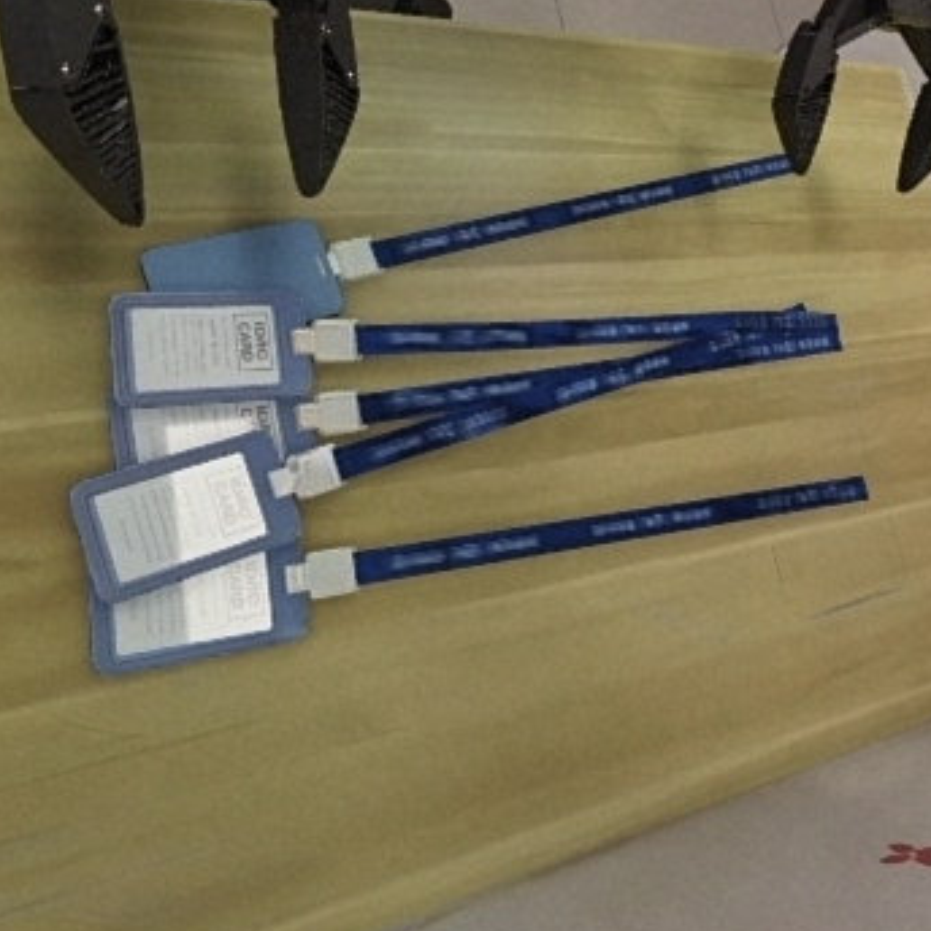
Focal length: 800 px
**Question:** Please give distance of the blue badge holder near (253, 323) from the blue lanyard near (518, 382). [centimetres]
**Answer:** 17.9 cm

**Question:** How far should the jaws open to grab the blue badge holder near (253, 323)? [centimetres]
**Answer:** 6.8 cm

